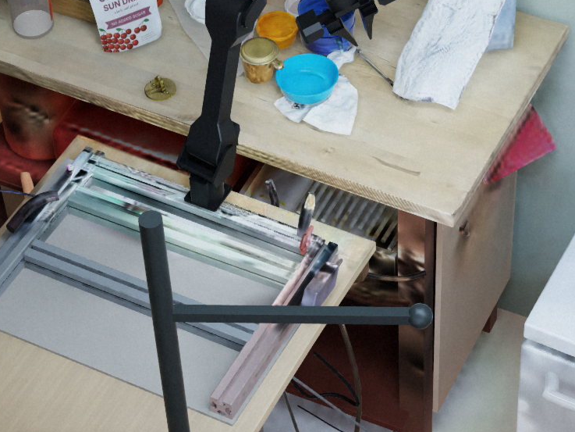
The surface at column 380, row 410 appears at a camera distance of 4.07m.
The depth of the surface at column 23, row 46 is 3.74m.
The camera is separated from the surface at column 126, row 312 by 3.34m.
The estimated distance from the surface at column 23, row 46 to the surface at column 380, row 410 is 1.05m.
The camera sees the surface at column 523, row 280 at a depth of 4.32m.
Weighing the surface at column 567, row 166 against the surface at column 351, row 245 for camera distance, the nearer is the surface at column 351, row 245.
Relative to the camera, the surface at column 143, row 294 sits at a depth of 3.31m.
